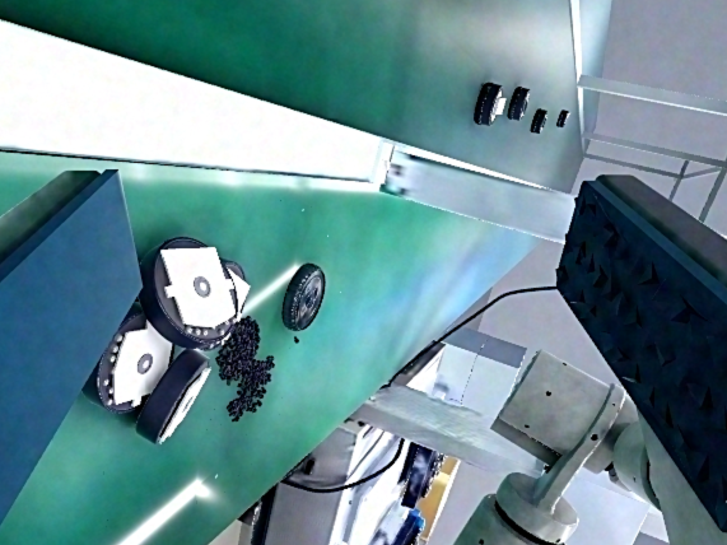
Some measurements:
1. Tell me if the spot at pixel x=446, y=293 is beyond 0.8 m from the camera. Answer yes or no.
yes
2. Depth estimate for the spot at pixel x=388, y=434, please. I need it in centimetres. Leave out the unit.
101.1
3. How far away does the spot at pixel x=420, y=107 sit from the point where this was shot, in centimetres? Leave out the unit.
62.4
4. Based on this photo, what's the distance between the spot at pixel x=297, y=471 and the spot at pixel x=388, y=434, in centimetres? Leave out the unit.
21.6
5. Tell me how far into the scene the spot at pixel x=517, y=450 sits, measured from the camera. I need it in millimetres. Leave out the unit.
798
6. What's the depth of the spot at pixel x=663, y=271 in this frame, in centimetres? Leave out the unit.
6.8
